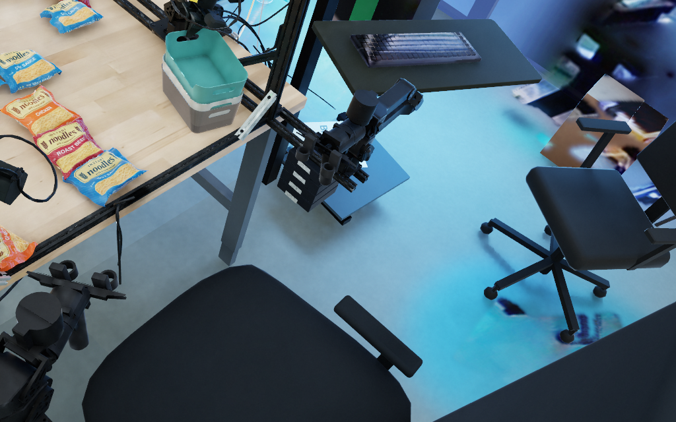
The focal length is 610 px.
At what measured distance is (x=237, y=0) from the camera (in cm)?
139.1

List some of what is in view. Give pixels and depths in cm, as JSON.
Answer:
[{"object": "grey plastic bin", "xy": [189, 114], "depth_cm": 148.6}, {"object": "green plastic bin", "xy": [196, 64], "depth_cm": 155.3}]

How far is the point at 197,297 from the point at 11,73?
67.8 centimetres

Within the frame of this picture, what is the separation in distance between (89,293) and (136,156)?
0.536m

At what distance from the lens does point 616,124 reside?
245.7cm

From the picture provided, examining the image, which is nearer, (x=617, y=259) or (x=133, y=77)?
(x=133, y=77)

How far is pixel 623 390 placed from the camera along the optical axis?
31.15 inches

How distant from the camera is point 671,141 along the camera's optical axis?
242.2 cm

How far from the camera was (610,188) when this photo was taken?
252.3 cm

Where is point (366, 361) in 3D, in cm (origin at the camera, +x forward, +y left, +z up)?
(148.9, -6.8, -36.8)

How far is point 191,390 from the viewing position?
1.315 meters

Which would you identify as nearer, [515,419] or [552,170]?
[515,419]

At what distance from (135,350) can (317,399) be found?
42.0cm

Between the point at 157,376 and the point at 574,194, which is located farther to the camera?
the point at 574,194

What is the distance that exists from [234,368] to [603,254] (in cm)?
151.9

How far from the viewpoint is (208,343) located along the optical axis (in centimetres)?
139.5

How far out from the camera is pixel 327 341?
1489 millimetres

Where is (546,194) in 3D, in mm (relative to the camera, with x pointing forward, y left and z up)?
(2404, -820, 64)
